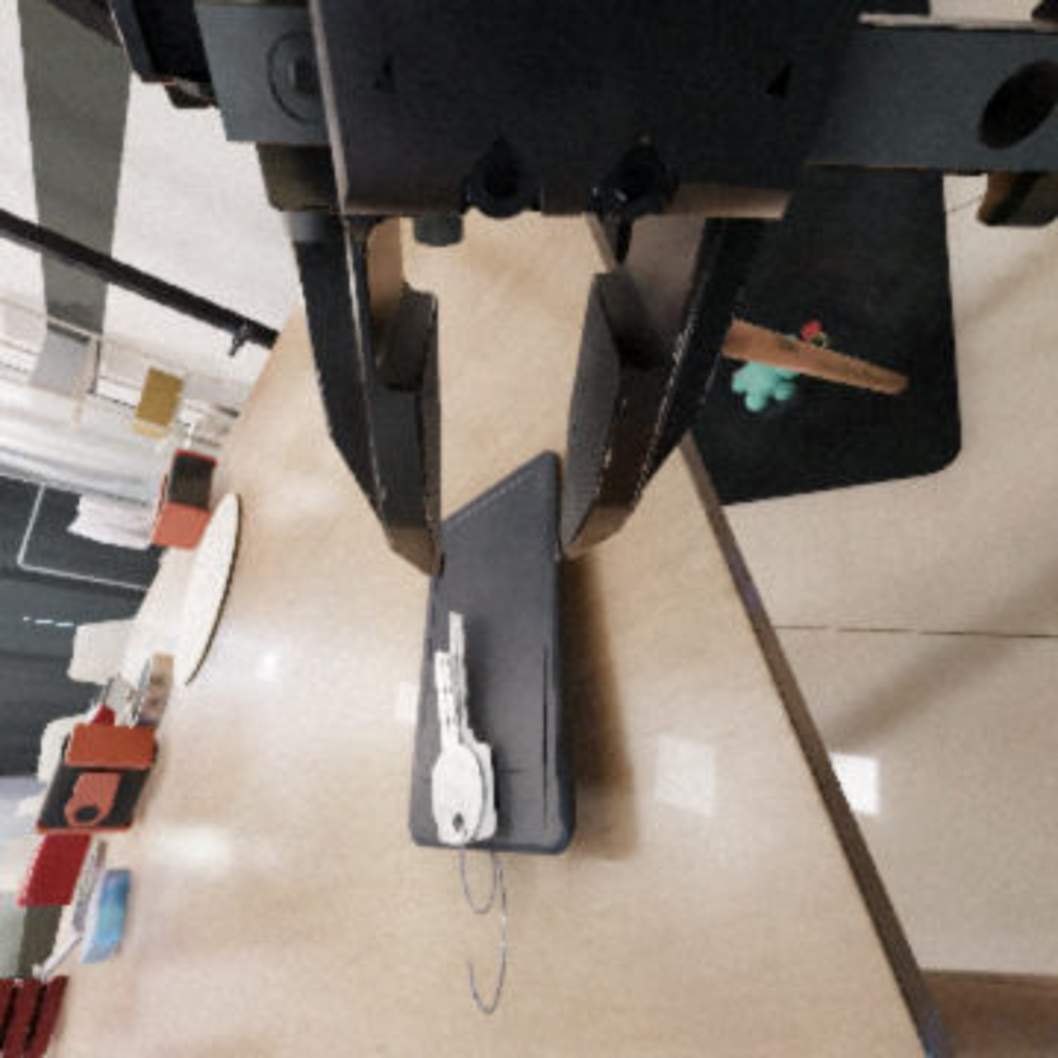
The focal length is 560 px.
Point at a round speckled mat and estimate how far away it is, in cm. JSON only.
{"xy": [198, 656], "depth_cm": 51.8}
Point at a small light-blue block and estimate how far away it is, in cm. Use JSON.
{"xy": [107, 927], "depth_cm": 49.4}
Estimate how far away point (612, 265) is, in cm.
18.9
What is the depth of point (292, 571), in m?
0.374
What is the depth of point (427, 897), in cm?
17.5
